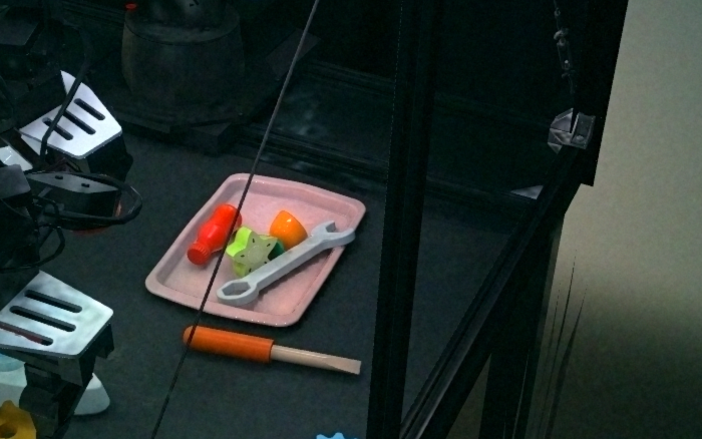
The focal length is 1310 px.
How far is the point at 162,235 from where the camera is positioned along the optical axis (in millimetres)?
1275

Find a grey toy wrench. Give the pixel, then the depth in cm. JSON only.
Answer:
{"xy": [288, 261], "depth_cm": 121.8}

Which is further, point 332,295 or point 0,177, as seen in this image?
point 332,295

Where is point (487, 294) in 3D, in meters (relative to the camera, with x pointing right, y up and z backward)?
(0.125, -0.068, -1.205)

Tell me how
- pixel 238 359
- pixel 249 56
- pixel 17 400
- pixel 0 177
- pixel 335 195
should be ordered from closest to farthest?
pixel 0 177 < pixel 17 400 < pixel 238 359 < pixel 335 195 < pixel 249 56

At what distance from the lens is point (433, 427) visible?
3.532ft

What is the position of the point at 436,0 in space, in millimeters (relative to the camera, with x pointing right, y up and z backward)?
(49, 125, -752)

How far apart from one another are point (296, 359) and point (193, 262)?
16.8 cm

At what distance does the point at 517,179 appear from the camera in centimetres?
139.6

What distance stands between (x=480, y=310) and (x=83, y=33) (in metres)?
0.437

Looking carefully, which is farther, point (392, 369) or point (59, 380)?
point (392, 369)

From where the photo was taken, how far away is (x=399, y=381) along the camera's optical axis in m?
0.920

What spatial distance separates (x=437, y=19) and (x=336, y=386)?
43.2 centimetres

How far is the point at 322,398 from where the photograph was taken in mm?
1096

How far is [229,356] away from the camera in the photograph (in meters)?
1.133

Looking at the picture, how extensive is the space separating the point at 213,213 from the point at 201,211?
1.7 cm

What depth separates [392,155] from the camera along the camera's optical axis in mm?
816

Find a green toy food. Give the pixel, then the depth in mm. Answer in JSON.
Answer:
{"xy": [255, 251], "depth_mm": 1212}

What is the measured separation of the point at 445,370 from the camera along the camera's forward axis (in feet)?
3.657
